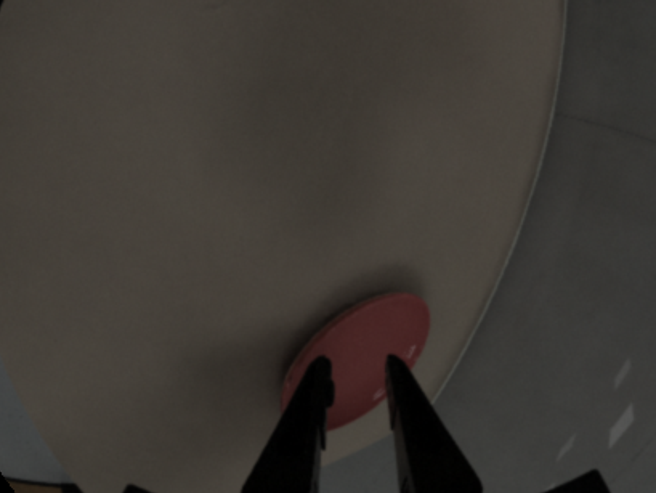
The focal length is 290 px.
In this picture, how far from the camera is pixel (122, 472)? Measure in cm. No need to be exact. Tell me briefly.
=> It's 17 cm away.
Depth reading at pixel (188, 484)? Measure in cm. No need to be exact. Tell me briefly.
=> 22 cm, roughly.
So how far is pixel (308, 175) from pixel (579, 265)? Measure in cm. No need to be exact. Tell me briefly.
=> The distance is about 42 cm.
